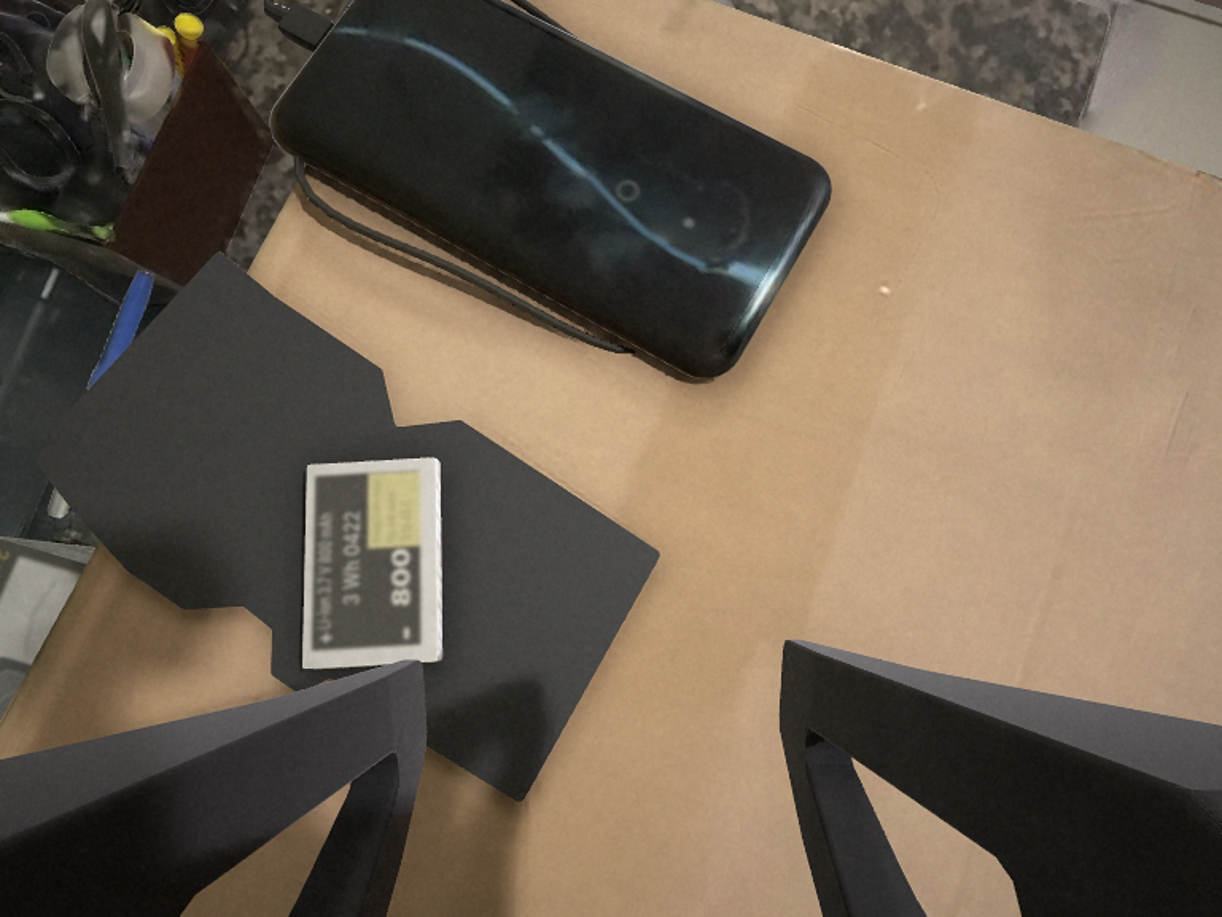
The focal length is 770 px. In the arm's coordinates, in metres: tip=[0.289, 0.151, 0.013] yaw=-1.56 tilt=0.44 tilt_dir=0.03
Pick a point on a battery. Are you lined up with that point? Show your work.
Battery: pixel (355, 534)
Where the gripper would land: (609, 659)
Offset right in the image ≈ -0.064 m
Offset up in the image ≈ 0.031 m
Image right, in the arm's axes = (cos(yaw), sin(yaw)) = (cos(-1.56), sin(-1.56)) = (0.011, -1.000)
Image up, in the arm's axes = (-sin(yaw), cos(yaw)) = (1.000, 0.011)
Move = offset right · image right + offset up · image up = -0.064 · (0.011, -1.000) + 0.031 · (1.000, 0.011) = (0.030, 0.064) m
Goal = tip + move = (0.289, 0.151) + (0.030, 0.064) = (0.319, 0.215) m
Distance to move = √(0.030² + 0.064²) = 0.071 m
Lined up (within 0.02 m)? 0.071 ≥ 0.02, so no
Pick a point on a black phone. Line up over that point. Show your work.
Black phone: pixel (599, 206)
Where the gripper would land: (609, 659)
Offset right in the image ≈ -0.004 m
Offset up in the image ≈ 0.120 m
Image right, in the arm's axes = (cos(yaw), sin(yaw)) = (cos(-1.56), sin(-1.56)) = (0.011, -1.000)
Image up, in the arm's axes = (-sin(yaw), cos(yaw)) = (1.000, 0.011)
Move = offset right · image right + offset up · image up = -0.004 · (0.011, -1.000) + 0.120 · (1.000, 0.011) = (0.120, 0.005) m
Goal = tip + move = (0.289, 0.151) + (0.120, 0.005) = (0.409, 0.156) m
Distance to move = √(0.120² + 0.005²) = 0.120 m
Lined up before moving (within 0.02 m)? 0.120 ≥ 0.02, so no
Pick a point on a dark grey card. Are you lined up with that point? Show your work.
Dark grey card: pixel (210, 371)
Where the gripper would land: (609, 659)
Offset right in the image ≈ -0.107 m
Offset up in the image ≈ 0.075 m
Image right, in the arm's axes = (cos(yaw), sin(yaw)) = (cos(-1.56), sin(-1.56)) = (0.011, -1.000)
Image up, in the arm's axes = (-sin(yaw), cos(yaw)) = (1.000, 0.011)
Move = offset right · image right + offset up · image up = -0.107 · (0.011, -1.000) + 0.075 · (1.000, 0.011) = (0.074, 0.108) m
Goal = tip + move = (0.289, 0.151) + (0.074, 0.108) = (0.363, 0.259) m
Distance to move = √(0.074² + 0.108²) = 0.131 m
Lined up (within 0.02 m)? 0.131 ≥ 0.02, so no
